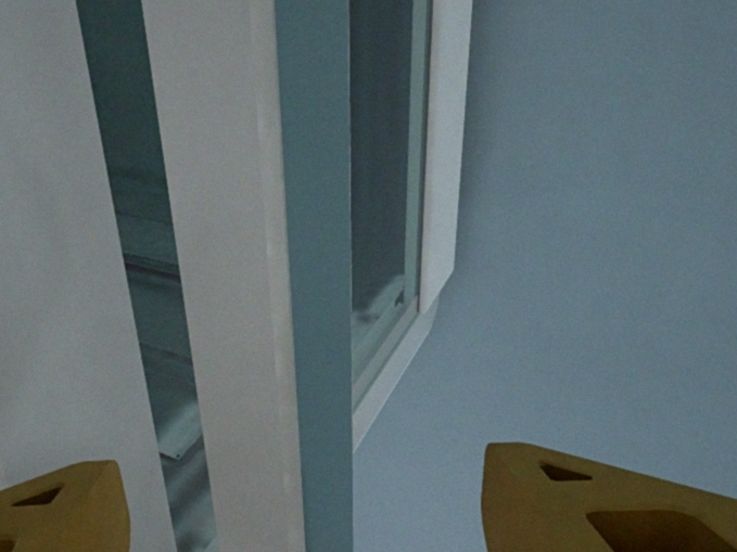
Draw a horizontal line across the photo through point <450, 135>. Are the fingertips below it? Yes
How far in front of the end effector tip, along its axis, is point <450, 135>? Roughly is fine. Approx. 20 centimetres
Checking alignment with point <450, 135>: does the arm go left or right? Right
